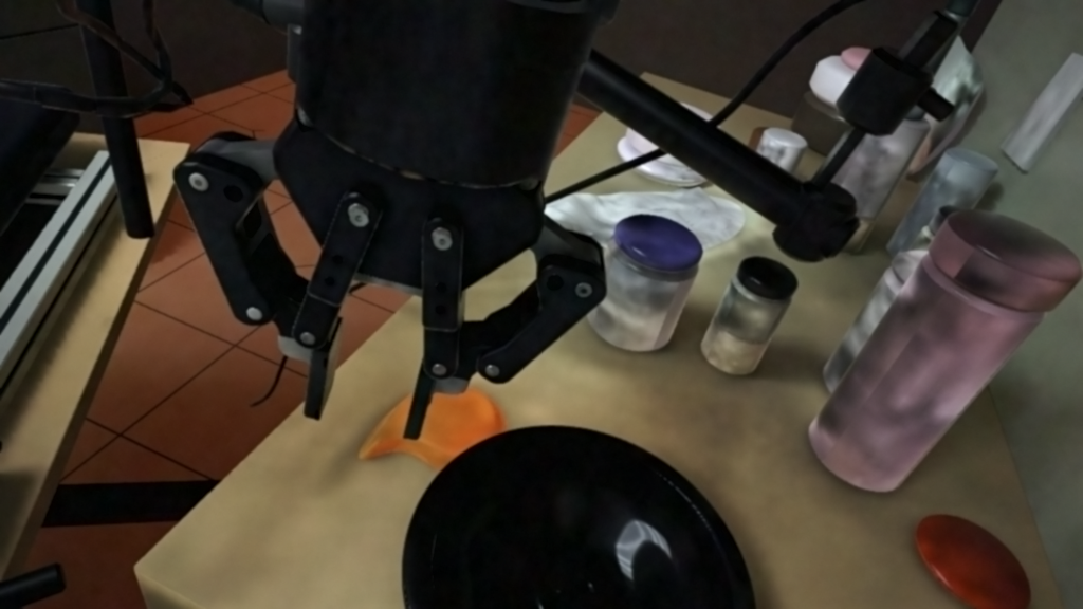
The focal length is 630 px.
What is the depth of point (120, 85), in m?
0.70
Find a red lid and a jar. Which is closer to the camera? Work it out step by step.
Red lid: at (983, 587), depth ≈ 41.9 cm
Jar: at (766, 308), depth ≈ 51.3 cm
Compare the depths: 41.9 < 51.3
Closer: red lid
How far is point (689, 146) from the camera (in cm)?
31.2
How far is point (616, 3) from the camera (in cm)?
23.0
